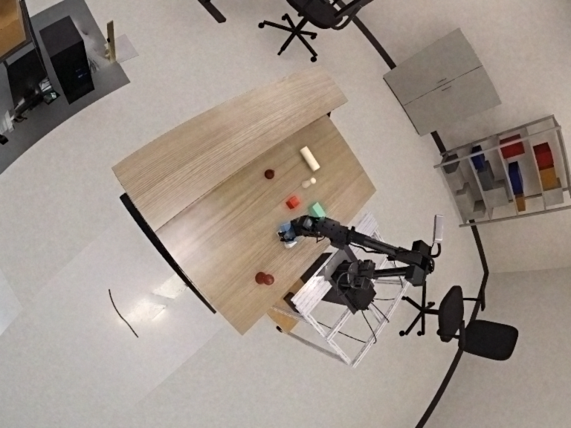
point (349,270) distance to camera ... 78 centimeters
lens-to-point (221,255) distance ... 68 centimeters
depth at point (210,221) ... 68 centimeters
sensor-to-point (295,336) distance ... 127 centimeters
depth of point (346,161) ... 98 centimeters
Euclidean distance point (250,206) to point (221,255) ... 17 centimeters
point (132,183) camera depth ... 47 centimeters
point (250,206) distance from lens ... 75 centimeters
